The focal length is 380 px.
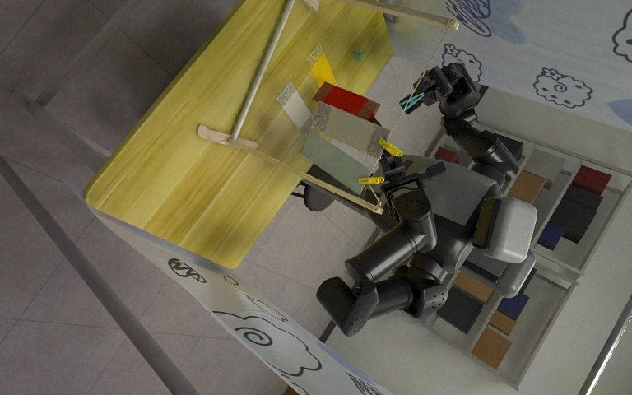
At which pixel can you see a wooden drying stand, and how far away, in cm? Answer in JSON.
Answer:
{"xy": [206, 134], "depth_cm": 97.1}

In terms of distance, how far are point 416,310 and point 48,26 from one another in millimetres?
1441

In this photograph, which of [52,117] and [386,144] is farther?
[52,117]

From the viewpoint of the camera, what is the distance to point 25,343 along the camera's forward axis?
167.2cm

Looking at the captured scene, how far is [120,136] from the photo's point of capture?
158.3cm

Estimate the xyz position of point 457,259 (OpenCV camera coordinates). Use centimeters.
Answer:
(38.4, 16.8, 103.5)

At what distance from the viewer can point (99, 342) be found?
1.975 m

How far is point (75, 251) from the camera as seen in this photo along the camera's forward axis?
671 millimetres

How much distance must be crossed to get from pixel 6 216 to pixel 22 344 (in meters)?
0.646

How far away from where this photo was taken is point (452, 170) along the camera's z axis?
109.8cm

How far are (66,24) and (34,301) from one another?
3.706 feet

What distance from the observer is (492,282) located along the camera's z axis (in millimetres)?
1170

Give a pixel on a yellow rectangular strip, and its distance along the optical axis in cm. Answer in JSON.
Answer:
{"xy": [322, 70], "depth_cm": 121.0}

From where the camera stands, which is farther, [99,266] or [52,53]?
[99,266]

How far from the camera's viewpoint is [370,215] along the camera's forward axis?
3.887 feet

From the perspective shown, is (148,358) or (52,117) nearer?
(148,358)

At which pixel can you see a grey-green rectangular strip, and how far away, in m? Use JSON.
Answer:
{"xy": [330, 158], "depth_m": 0.938}

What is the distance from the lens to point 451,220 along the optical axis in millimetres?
1031

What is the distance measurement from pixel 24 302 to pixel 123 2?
4.146 feet

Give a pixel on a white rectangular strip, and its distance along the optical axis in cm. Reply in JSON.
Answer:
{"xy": [305, 118], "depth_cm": 125.1}

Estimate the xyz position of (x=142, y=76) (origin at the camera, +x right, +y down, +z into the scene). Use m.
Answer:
(-0.698, -0.489, 1.543)
